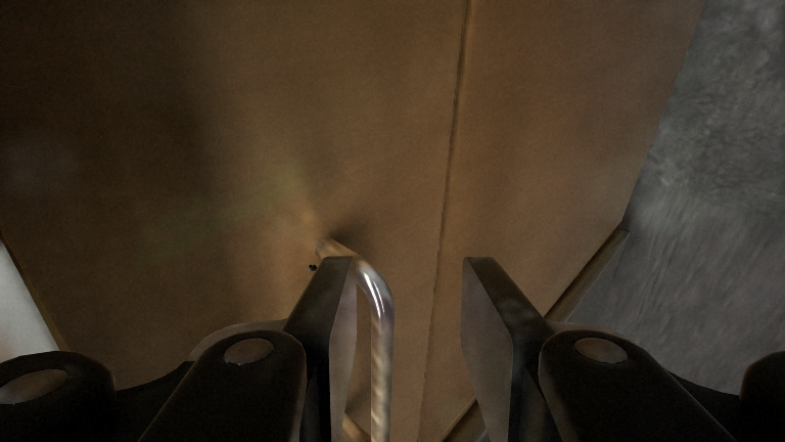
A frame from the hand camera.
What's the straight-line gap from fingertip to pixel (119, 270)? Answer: 6.8 centimeters
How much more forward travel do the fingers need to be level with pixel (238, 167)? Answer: 2.5 centimeters
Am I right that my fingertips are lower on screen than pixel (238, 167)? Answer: Yes
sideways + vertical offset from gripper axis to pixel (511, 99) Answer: Right by 6.1 centimeters / up by 5.4 centimeters
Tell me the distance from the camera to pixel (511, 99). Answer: 21.8 centimeters
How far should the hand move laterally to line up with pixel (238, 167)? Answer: Left by 4.4 centimeters
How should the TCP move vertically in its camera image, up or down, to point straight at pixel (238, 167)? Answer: Up
